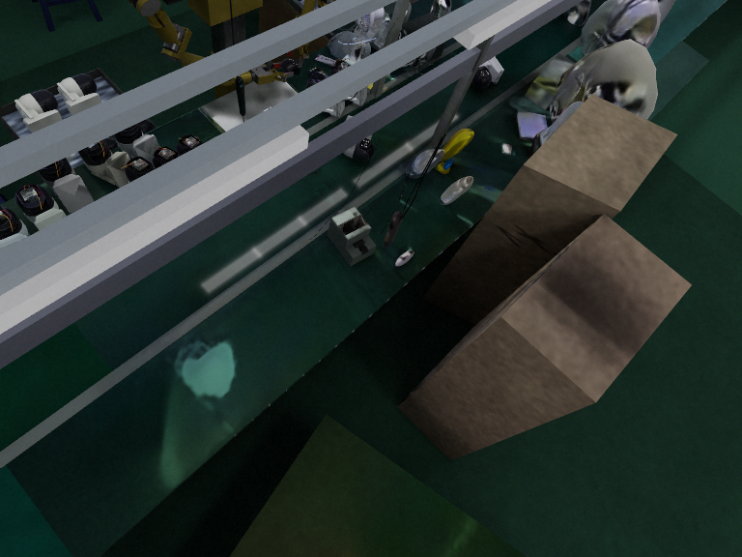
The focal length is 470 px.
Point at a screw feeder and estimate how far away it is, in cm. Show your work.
Location: (348, 239)
Edges: (337, 215), (367, 256)
Apparent span = √((367 - 337)² + (256 - 215)²) = 51 px
Real span ≈ 23.1 cm
Depth = focal length · real span / apparent span = 470 · 23.1 / 51 = 212.9 cm
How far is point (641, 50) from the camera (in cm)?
238.3
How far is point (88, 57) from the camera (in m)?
3.260
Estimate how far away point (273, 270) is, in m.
2.006
